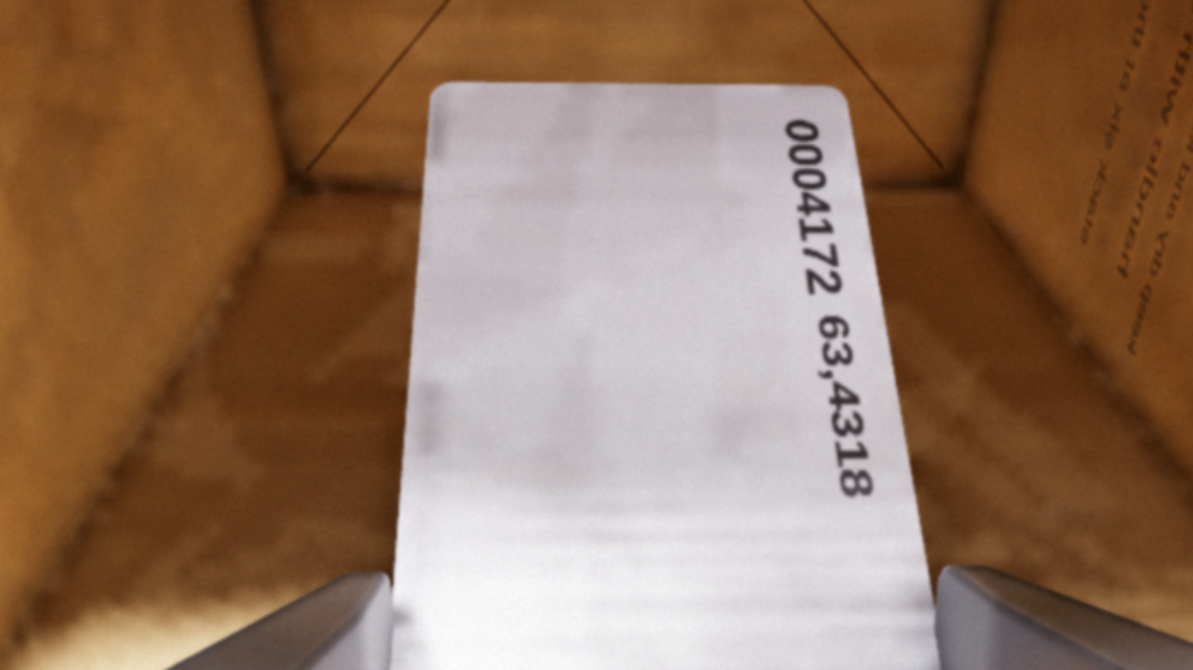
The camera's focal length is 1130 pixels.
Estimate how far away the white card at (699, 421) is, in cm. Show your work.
Real span ≈ 5.4 cm
Edge pixels: (406, 421), (902, 421)
Span in pixels = 902 − 406 = 496 px
Distance = focal length × real span / span in pixels = 1130 × 5.4 / 496 = 12.3 cm
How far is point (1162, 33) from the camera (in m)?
0.16
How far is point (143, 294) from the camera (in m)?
0.17
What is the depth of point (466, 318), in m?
0.13
